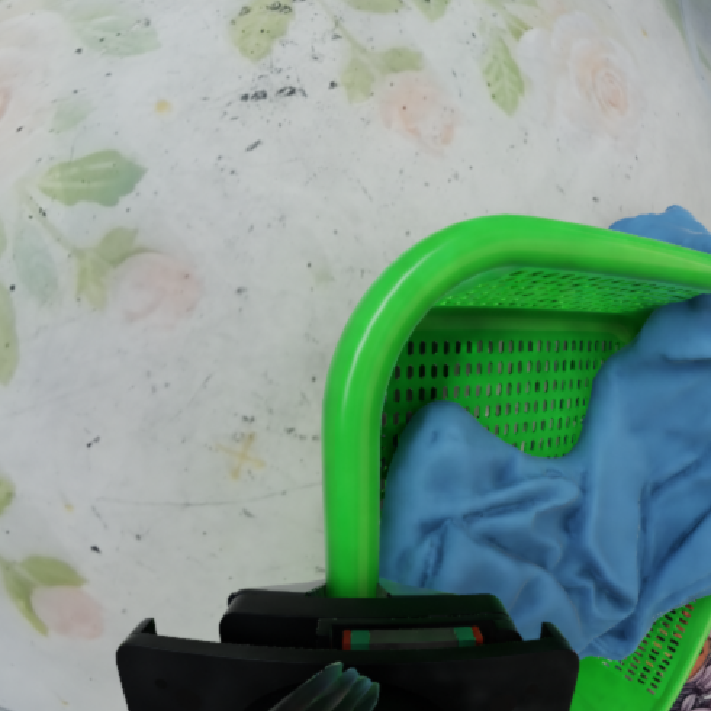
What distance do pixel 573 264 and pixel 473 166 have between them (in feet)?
0.377

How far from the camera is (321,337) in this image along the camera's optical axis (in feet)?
0.744

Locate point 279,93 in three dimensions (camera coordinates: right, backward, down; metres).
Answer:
(-0.037, -0.205, -0.128)

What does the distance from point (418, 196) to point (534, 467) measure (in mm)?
155

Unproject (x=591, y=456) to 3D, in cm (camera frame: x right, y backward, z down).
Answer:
(13.9, -25.1, 5.7)

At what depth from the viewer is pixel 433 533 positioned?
21.1 centimetres

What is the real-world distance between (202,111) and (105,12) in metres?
0.083

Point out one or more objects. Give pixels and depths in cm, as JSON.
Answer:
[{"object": "green plastic basket", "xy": [446, 273], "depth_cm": 13.2}]

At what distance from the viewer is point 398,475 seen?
22.3 cm

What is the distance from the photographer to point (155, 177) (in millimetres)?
195

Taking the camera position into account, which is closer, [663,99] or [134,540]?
[134,540]

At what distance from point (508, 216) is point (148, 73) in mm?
179

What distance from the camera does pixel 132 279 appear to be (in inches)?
7.82

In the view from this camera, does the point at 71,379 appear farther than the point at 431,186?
No

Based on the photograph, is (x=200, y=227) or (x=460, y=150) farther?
(x=460, y=150)

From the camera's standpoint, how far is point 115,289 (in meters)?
0.197

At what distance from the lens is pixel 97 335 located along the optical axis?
0.197 m

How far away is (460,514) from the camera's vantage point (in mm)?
215
